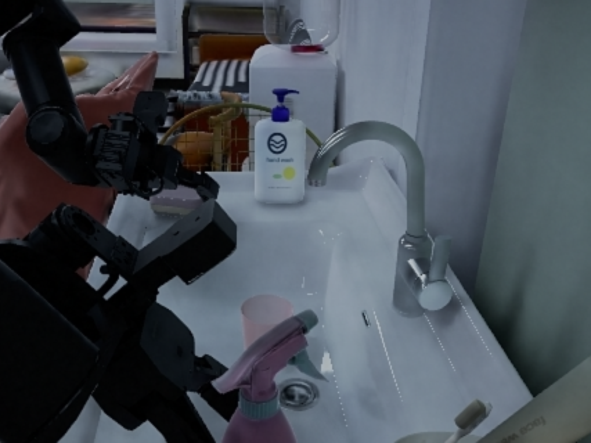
[INFO] the chrome tap at 403,299 depth value: 89.5 centimetres.
[INFO] the rounded rectangular block at 165,209 depth (from camera): 117.3 centimetres.
[INFO] further back: the toothbrush at 472,417 or the white pump bottle at 288,148: The white pump bottle.
[INFO] the metallic sink drain at 299,389 distance from lens: 96.1 centimetres.
[INFO] the point at 119,197 depth (from camera): 120.1 centimetres.
[INFO] farther from camera (the point at 566,288 vs the point at 512,97): The point at 512,97.
[INFO] the point at 125,367 depth estimate: 46.8 centimetres.
